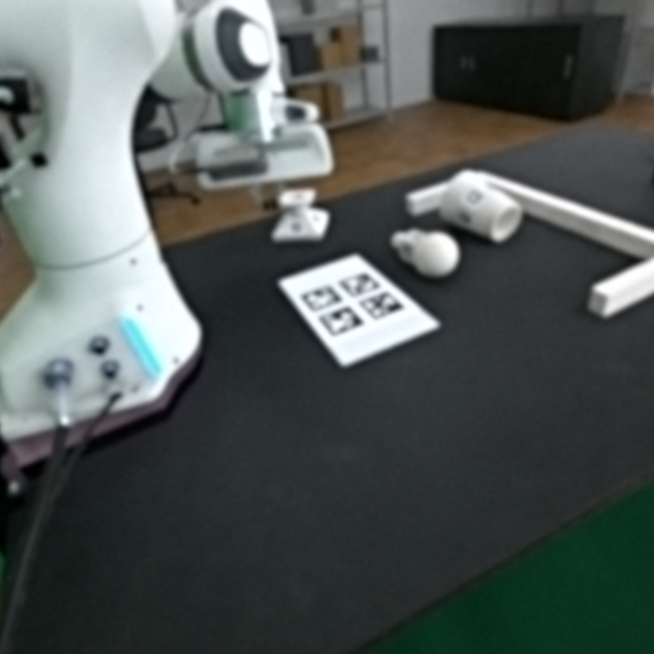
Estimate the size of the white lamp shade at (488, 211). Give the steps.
True span ≈ 12.2 cm
Edge pixels: (445, 189), (516, 225)
Apparent span = √((516 − 445)² + (225 − 189)²) = 80 px
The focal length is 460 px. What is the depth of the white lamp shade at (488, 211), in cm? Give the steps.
Depth = focal length × true span / apparent span = 460 × 12.2 / 80 = 70.2 cm
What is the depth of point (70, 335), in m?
0.424
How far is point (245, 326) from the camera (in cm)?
60.5
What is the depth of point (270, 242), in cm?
80.4
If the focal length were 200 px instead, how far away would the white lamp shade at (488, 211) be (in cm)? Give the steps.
Depth = focal length × true span / apparent span = 200 × 12.2 / 80 = 30.5 cm
